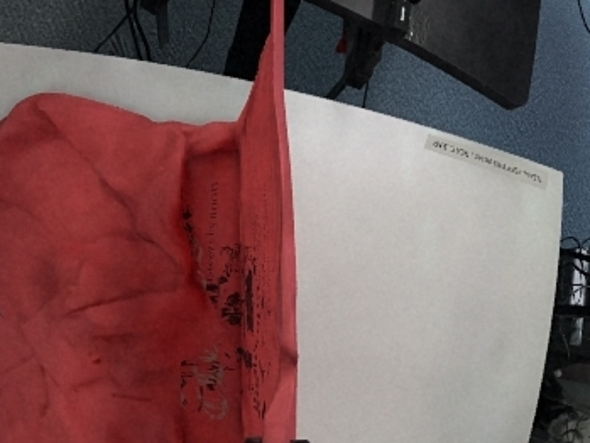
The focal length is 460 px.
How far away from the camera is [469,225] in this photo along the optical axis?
18.61 inches

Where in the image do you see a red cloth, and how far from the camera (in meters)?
(93, 264), 0.375 meters

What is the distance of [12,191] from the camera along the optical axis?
14.54 inches

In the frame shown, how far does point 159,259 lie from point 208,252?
0.146 ft

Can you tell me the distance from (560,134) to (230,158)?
146.0 cm

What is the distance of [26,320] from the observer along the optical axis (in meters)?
0.360

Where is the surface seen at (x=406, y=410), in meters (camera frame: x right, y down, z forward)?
(0.116, 0.193, 0.436)

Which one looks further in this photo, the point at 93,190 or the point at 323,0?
the point at 323,0

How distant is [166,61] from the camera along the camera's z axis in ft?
3.792

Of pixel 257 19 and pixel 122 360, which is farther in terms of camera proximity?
pixel 257 19

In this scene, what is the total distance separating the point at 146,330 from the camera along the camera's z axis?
37.9cm

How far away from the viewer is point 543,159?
140.5 centimetres

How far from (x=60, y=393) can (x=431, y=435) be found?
37.7cm

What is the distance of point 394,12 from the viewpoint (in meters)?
0.377

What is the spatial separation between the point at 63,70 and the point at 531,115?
147.4cm

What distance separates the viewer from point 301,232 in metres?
0.431

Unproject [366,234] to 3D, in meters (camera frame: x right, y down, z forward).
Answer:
(0.069, 0.012, 0.445)

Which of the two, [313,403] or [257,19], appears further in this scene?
[257,19]
